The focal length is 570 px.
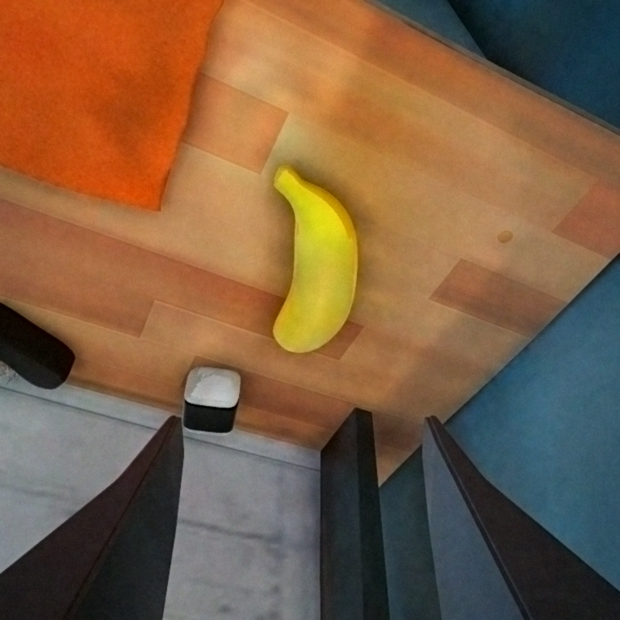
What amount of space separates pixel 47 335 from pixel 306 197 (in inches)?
6.56

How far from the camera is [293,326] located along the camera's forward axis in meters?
0.280

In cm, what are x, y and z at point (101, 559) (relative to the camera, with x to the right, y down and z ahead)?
(-3.6, 4.3, 9.8)

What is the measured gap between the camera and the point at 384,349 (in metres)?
0.327

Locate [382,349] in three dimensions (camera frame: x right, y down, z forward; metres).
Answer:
(0.041, 0.023, 0.328)

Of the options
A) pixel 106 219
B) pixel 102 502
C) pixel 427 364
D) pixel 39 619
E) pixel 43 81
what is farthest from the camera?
pixel 427 364

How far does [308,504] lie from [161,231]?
0.195 m

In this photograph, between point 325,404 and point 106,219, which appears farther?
point 325,404

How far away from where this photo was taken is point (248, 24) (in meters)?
0.212

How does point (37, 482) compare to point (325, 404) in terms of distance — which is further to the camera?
point (325, 404)

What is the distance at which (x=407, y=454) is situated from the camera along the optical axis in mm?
397

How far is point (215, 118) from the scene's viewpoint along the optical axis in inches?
9.29

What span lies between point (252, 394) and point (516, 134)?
0.681 feet

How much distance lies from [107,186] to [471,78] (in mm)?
156

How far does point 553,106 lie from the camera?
0.234 metres

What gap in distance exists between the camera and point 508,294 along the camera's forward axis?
301 mm

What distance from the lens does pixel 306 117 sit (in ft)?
0.775

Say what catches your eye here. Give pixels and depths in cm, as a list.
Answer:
- small dark brush (29,361): 29.6 cm
